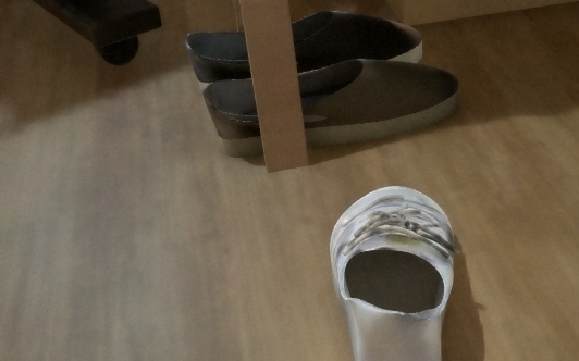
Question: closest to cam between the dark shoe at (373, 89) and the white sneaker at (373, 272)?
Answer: the white sneaker

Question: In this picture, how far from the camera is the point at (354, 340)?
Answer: 640 mm

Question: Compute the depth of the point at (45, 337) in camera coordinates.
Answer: 703 mm

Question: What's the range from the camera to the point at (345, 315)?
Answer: 673 mm

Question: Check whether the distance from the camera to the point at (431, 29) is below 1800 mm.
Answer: yes

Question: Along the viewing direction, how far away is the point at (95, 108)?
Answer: 1009 mm

